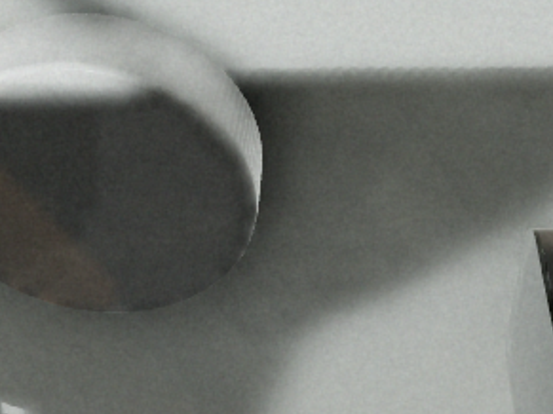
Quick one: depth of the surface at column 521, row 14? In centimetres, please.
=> Approximately 10.9cm.
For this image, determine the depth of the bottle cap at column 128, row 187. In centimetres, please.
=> I'd estimate 11.5cm.
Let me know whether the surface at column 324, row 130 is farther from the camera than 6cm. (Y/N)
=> Y
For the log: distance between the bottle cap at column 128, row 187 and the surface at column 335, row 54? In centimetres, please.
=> That's roughly 3.0cm.
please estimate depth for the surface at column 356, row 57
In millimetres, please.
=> About 114mm from the camera.
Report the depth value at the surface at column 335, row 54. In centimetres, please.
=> The camera is 11.4cm from the surface at column 335, row 54.
